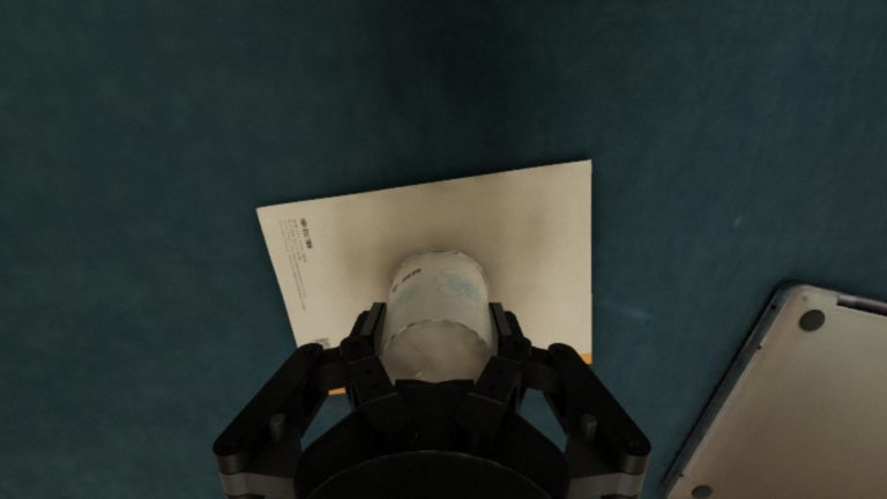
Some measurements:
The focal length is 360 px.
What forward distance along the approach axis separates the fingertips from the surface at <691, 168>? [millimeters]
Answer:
That'd be 47 mm.
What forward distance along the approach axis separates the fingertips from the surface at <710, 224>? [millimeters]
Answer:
That'd be 47 mm.
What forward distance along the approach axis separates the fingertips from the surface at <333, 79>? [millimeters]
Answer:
That'd be 45 mm.
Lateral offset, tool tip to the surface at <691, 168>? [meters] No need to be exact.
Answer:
Should be 0.16 m right.
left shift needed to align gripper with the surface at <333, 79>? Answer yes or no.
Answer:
Yes
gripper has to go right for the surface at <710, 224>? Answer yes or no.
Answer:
Yes
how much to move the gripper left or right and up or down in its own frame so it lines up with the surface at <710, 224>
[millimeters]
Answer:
Move the gripper 181 mm right and 43 mm up.
